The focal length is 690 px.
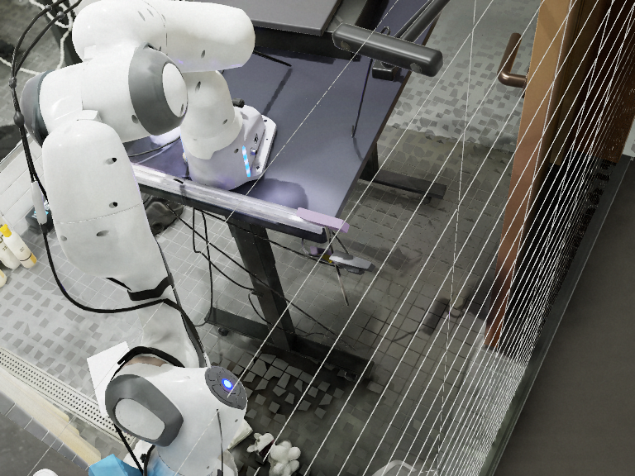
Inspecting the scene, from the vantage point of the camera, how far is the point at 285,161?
145.2 cm

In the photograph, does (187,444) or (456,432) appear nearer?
(187,444)

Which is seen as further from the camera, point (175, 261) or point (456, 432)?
point (175, 261)

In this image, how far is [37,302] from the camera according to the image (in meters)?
2.458

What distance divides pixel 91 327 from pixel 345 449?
977 millimetres

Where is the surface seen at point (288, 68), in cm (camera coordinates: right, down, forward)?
(-6.7, -40.0, 162.5)

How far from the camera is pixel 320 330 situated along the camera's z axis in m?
2.263

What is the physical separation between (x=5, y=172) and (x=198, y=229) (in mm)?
716

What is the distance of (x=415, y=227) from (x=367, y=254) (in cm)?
20.4

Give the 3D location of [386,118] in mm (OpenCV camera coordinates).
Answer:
(151, -260, 1506)

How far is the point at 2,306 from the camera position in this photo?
2.467 m

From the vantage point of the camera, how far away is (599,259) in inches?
94.65

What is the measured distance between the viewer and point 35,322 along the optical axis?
2.410 meters

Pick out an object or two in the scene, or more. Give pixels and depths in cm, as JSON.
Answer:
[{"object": "cream bottle", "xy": [27, 259], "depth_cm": 251.5}, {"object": "plush dog", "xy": [281, 449], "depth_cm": 199.2}]

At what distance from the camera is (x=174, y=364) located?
36.91 inches

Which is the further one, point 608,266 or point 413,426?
point 608,266

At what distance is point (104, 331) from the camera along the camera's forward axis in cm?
235.6

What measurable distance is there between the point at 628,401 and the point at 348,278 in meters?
0.952
